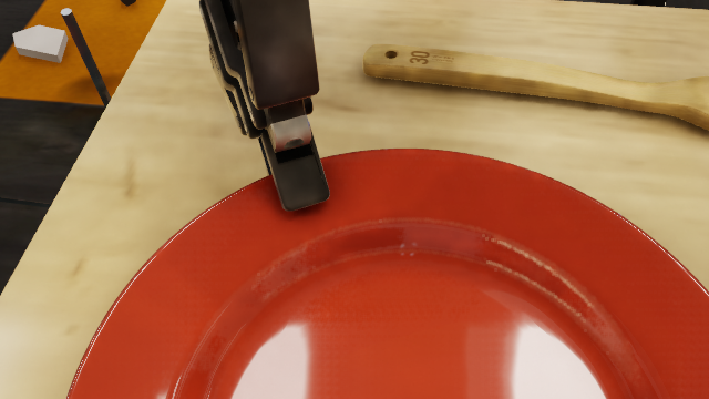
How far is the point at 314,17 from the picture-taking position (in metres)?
0.435

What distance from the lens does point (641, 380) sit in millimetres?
246

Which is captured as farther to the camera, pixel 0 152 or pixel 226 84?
pixel 0 152

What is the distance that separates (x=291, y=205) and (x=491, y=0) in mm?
256

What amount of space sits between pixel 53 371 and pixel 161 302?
0.058 meters

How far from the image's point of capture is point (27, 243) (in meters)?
1.287

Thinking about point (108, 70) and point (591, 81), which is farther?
point (108, 70)

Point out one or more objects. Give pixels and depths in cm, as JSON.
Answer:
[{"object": "wooden spatula", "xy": [531, 78], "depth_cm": 37.0}]

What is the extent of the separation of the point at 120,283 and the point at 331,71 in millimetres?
184

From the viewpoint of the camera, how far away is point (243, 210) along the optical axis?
0.280 m

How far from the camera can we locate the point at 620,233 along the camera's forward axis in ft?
0.895

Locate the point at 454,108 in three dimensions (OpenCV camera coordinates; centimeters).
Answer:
(5.9, -5.4, 37.2)

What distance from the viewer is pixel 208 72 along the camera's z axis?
1.294 feet

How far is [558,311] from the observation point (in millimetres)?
272

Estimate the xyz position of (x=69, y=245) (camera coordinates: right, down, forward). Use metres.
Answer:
(-0.139, 0.022, 0.306)

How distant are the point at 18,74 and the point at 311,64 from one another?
1.642 m

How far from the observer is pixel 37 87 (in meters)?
1.600

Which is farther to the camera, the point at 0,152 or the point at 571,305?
the point at 0,152
